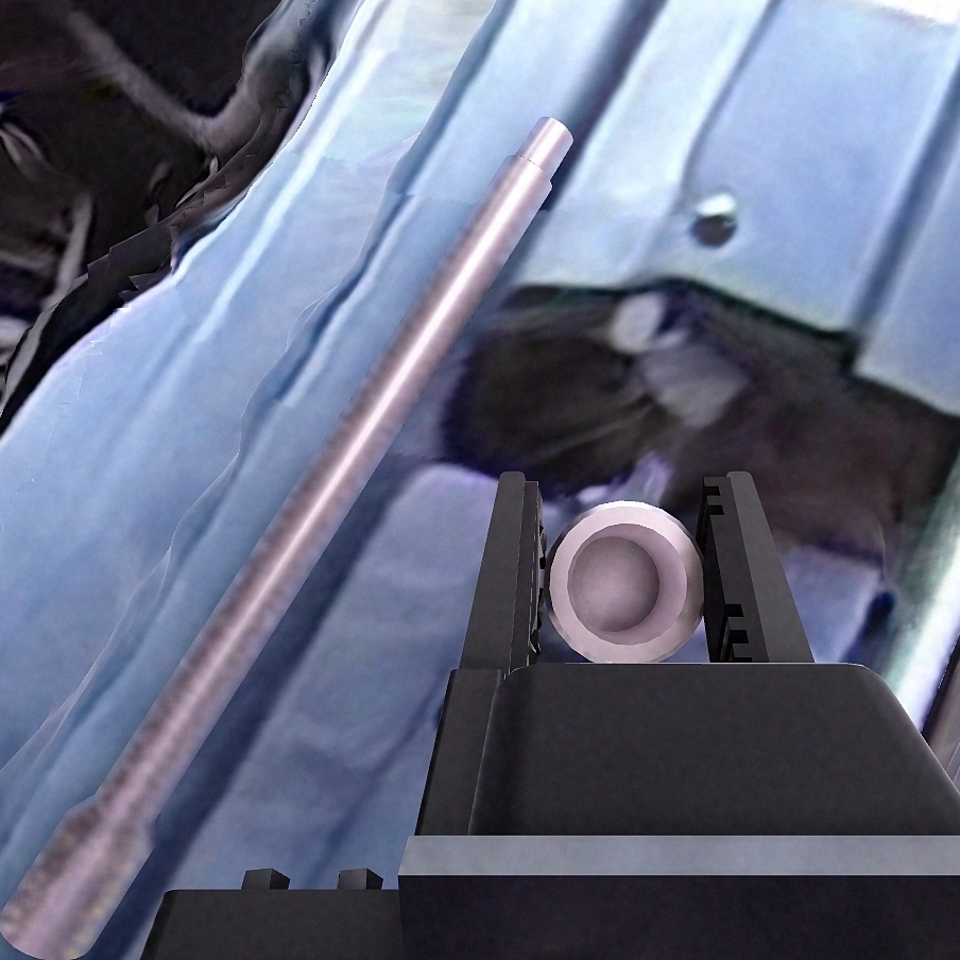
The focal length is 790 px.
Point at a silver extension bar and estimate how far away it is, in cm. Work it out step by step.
Pixel: (151, 761)
Edge pixels: (29, 955), (565, 127)
Span in pixels = sqrt((565 - 29)^2 + (955 - 127)^2) = 986 px
Real span ≈ 25.0 cm
Distance from the camera = focal length * real span / span in pixels = 790 * 25.0 / 986 = 20.0 cm
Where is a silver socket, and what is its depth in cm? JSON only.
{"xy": [599, 606], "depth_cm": 13.8}
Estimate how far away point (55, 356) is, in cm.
26.1
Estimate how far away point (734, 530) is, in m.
0.11
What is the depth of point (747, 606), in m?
0.10
